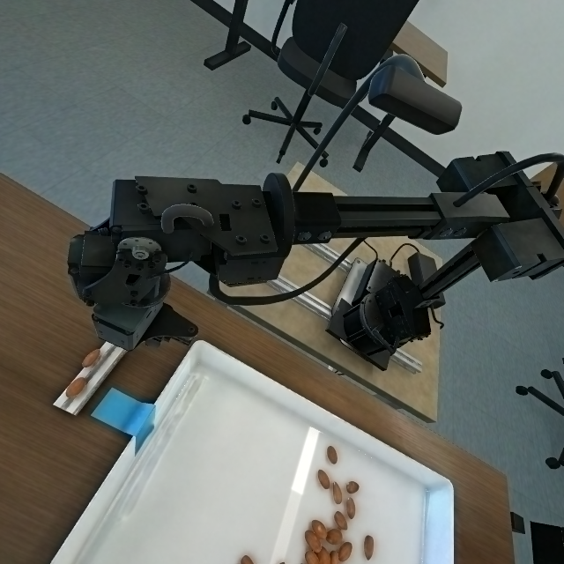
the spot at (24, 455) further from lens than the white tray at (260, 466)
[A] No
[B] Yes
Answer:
[A]
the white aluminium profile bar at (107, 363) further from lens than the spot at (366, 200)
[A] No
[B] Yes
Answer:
[B]
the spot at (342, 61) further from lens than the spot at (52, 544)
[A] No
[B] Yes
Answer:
[B]
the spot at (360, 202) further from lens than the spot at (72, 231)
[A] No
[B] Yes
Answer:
[A]
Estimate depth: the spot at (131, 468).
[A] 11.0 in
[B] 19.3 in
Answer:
[A]
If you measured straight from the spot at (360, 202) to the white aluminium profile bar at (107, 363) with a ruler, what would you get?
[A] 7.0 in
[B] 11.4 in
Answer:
[B]
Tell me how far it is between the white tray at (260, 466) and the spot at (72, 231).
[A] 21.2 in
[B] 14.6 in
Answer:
[B]
